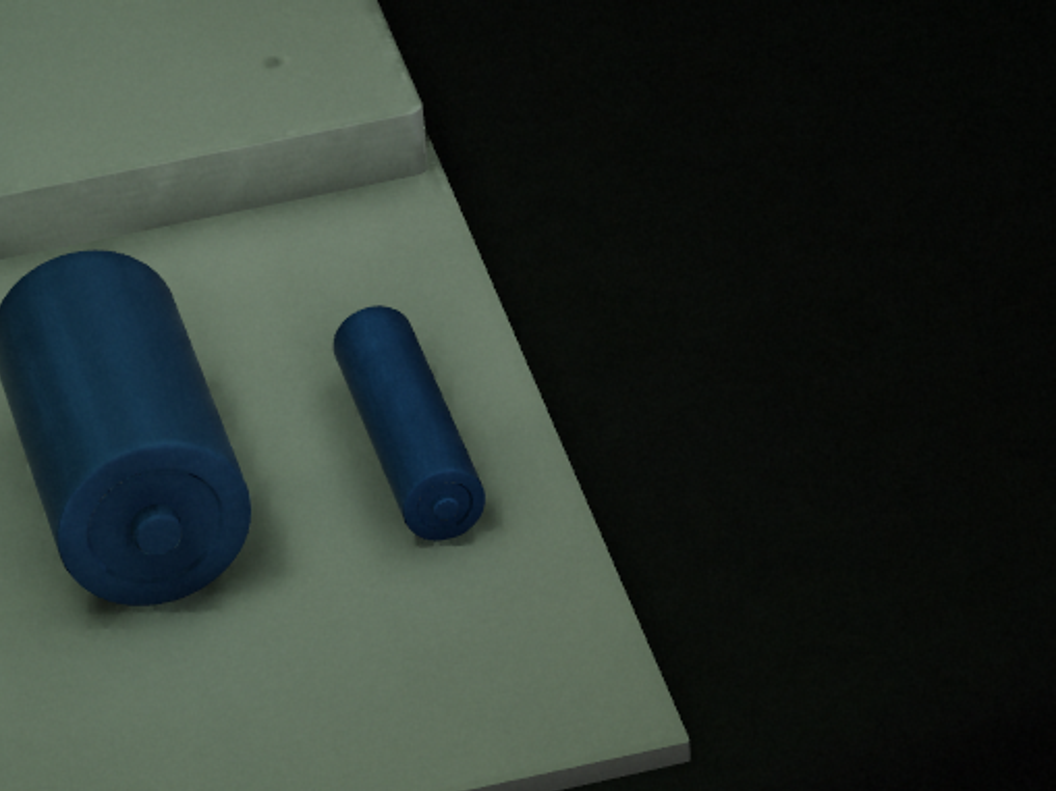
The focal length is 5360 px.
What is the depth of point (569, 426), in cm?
91.8
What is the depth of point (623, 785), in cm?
83.9
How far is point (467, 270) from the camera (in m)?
0.945
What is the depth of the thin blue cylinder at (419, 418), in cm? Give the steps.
Physical span ≈ 1.4 cm
Edges: (369, 440), (448, 406)
Span in the image = sqrt((448 - 369)^2 + (440 - 406)^2) = 86 px
Depth = focal length * physical span / span in the image = 5360 * 1.4 / 86 = 87.3 cm
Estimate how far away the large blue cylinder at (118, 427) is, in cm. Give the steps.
Physical span ≈ 3.2 cm
Edges: (27, 459), (211, 395)
Span in the image = sqrt((211 - 27)^2 + (459 - 395)^2) = 195 px
Depth = focal length * physical span / span in the image = 5360 * 3.2 / 195 = 88.0 cm
